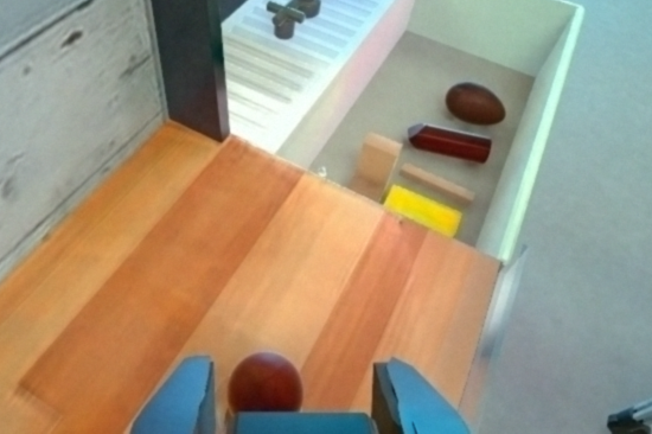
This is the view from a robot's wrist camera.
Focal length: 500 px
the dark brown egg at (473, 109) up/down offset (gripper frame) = up 5.7 centimetres
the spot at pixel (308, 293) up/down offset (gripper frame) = down 2.9 centimetres
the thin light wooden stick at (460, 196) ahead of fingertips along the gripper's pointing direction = 28.9 centimetres
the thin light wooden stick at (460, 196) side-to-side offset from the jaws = right 15.6 centimetres
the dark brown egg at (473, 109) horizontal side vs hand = right
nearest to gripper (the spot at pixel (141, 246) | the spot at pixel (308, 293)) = the spot at pixel (308, 293)
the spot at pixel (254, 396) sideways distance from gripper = left 1.4 centimetres
